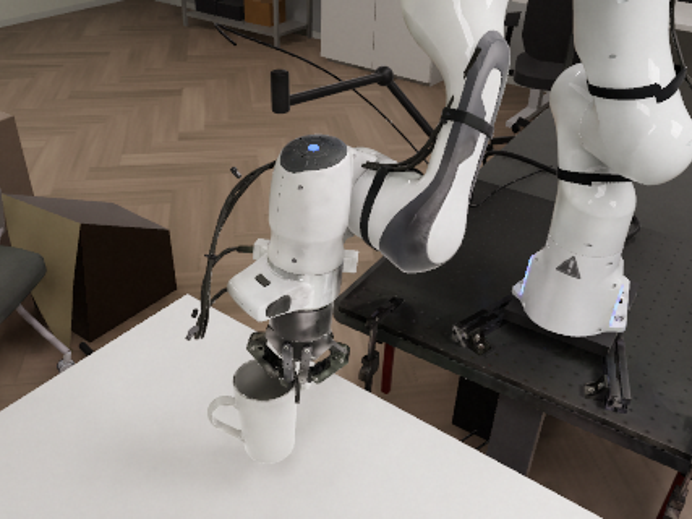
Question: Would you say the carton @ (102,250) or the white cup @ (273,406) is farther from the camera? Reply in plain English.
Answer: The carton is deeper.

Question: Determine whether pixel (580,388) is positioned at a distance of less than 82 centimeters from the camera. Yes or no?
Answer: no

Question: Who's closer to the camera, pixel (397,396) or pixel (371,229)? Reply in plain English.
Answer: Should be pixel (371,229).

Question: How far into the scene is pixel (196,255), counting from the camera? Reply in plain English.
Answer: Close to 274.5 centimeters.

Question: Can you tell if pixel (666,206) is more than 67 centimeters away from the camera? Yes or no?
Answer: yes

